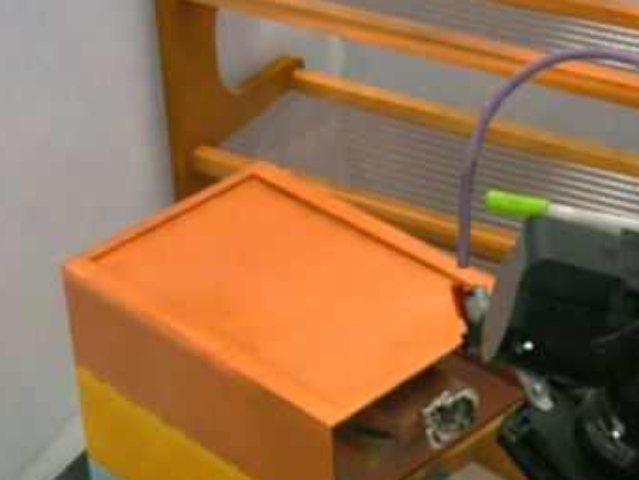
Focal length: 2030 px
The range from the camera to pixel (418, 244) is 121cm.
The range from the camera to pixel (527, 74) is 102cm.
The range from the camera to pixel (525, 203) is 135cm.
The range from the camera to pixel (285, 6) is 132cm.
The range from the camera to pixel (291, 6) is 131cm.
